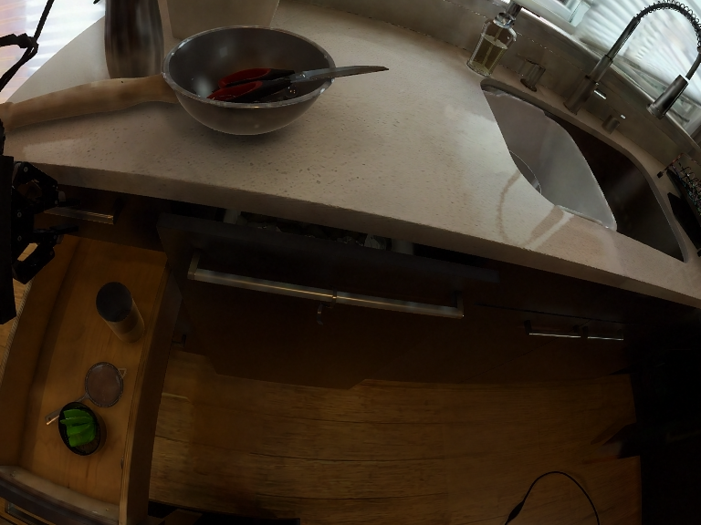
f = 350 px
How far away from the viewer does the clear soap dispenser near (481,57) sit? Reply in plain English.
The range from the camera to the clear soap dispenser near (481,57) is 62.7 centimetres.
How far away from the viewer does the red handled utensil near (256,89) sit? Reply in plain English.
The range from the camera to the red handled utensil near (256,89) is 33.6 centimetres.
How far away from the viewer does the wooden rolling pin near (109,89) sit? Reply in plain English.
The range from the camera to the wooden rolling pin near (109,89) is 31.3 centimetres.
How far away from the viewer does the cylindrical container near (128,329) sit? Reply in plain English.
The range from the camera to the cylindrical container near (128,329) is 46.0 centimetres.
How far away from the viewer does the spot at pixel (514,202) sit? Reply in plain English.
The range from the camera to the spot at pixel (514,202) is 44.1 centimetres.
